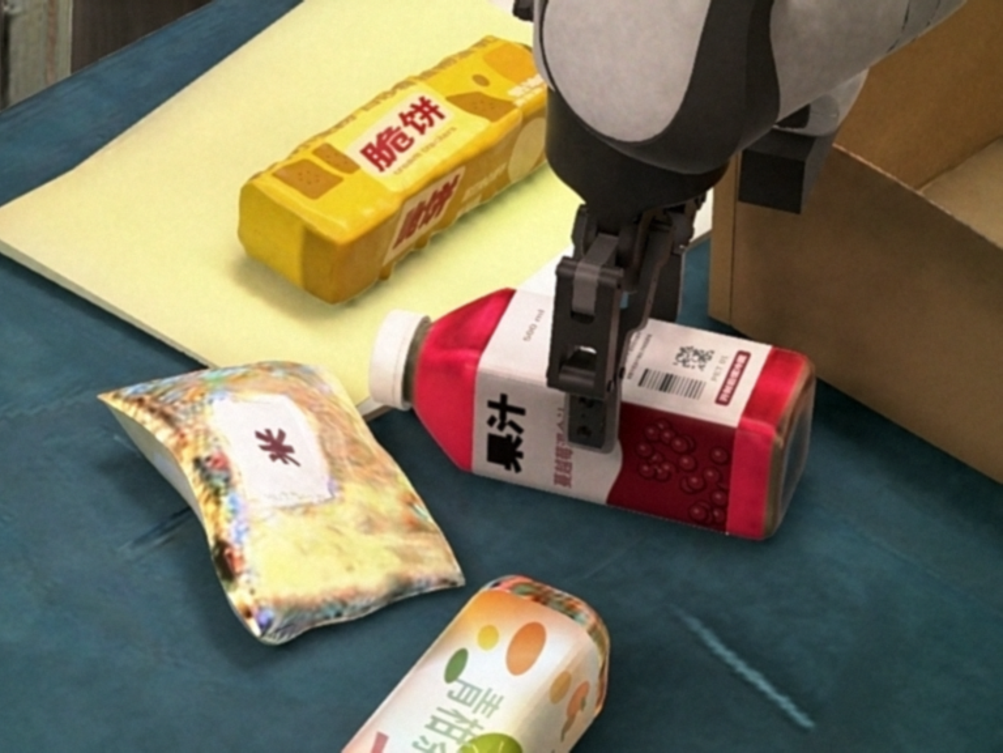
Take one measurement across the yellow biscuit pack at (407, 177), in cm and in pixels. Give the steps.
Actual size ≈ 6.6 cm
Endpoints: (360, 107), (441, 229)
Apparent size = √((441 − 360)² + (229 − 107)²) = 146 px
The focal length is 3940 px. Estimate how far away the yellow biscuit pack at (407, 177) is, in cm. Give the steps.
Distance = focal length × actual size ÷ apparent size = 3940 × 6.6 ÷ 146 = 178.1 cm
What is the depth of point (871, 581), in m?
1.63
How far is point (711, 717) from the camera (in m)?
1.56
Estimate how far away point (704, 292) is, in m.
1.78
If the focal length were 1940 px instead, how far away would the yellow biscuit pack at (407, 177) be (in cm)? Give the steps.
Distance = focal length × actual size ÷ apparent size = 1940 × 6.6 ÷ 146 = 87.7 cm
